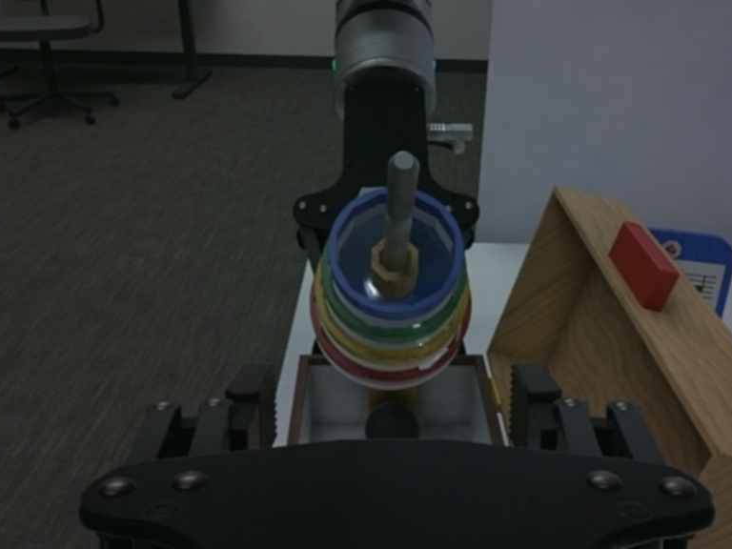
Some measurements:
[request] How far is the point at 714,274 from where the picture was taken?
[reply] ~0.524m.
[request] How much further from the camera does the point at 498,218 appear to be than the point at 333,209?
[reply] ~0.570m.
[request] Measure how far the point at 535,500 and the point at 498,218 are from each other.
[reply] ~0.847m.
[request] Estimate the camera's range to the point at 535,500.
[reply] ~0.104m.
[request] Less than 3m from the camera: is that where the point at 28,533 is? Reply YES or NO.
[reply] YES.
